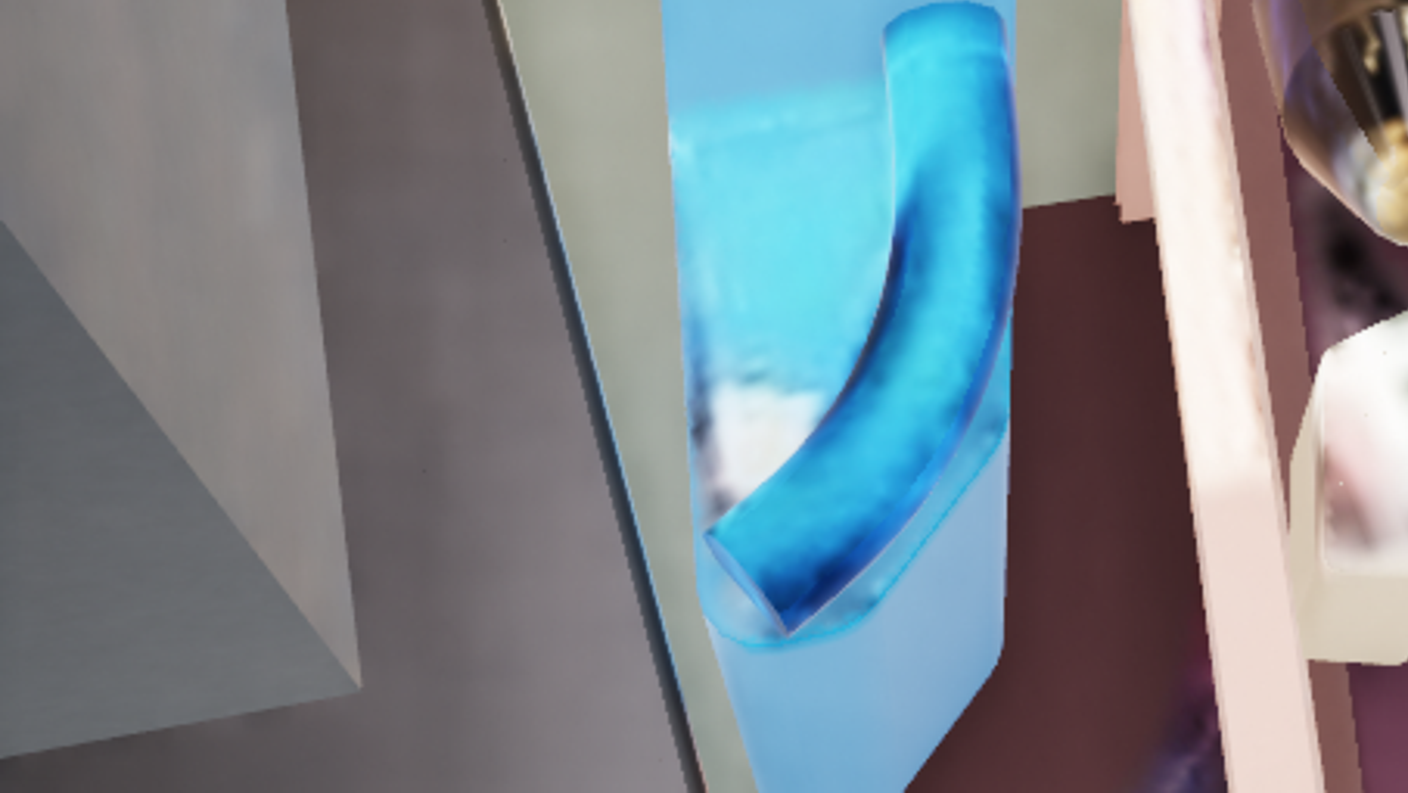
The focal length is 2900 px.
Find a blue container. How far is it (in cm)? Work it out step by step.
Position in the image: (853, 539)
Edges: (681, 340), (1009, 331)
Size in pixels = sqrt((1009 - 681)**2 + (340 - 331)**2) = 328 px
Actual size ~ 7.7 cm
Depth = focal length * actual size / size in pixels = 2900 * 7.7 / 328 = 68.1 cm
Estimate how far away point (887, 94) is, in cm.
68.4
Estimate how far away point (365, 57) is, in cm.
74.6
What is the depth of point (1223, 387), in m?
0.553
